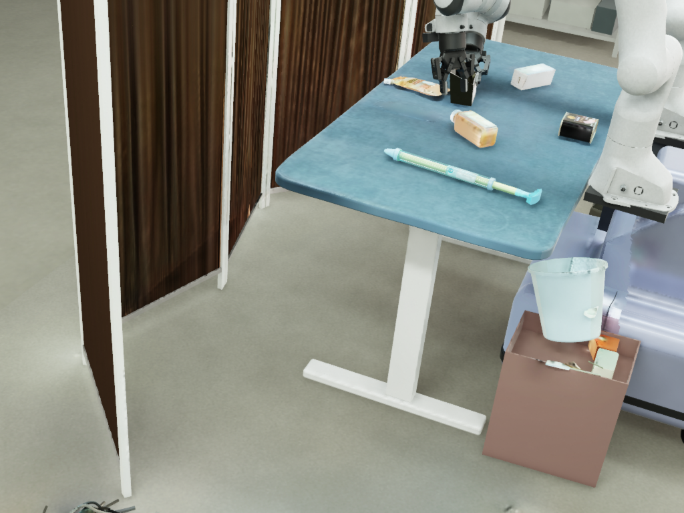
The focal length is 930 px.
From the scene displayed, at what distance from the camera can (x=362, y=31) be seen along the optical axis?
136.45 inches

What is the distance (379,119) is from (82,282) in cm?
94.6

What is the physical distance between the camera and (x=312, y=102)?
3.529 m

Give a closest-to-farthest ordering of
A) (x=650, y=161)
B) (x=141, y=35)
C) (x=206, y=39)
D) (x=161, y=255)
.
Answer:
(x=650, y=161)
(x=141, y=35)
(x=206, y=39)
(x=161, y=255)

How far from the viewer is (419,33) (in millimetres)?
3599

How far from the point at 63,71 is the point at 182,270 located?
0.860 meters

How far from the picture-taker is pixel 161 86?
8.485 feet

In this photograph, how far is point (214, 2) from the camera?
8.566ft

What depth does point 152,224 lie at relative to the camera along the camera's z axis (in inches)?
109.28

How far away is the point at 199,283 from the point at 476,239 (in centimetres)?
119.7

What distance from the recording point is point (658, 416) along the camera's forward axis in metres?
2.570

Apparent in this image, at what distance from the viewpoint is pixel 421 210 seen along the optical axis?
2214 millimetres

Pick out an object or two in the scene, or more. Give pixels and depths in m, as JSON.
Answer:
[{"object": "open carton", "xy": [554, 434], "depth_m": 2.462}, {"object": "bucket", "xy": [566, 295], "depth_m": 2.360}, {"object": "orange bottle", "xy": [487, 136], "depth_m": 2.536}, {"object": "white box", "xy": [534, 74], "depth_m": 2.949}, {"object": "black food can", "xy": [574, 124], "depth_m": 2.629}, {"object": "orange spout pouch", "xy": [417, 85], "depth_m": 2.857}]

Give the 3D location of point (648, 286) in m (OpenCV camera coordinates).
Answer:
(0.860, 0.085, 2.605)

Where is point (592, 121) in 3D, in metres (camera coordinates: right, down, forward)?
(0.716, -0.387, 2.654)

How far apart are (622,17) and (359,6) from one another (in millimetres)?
1436

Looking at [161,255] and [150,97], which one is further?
[161,255]

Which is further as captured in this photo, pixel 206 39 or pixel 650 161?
pixel 206 39
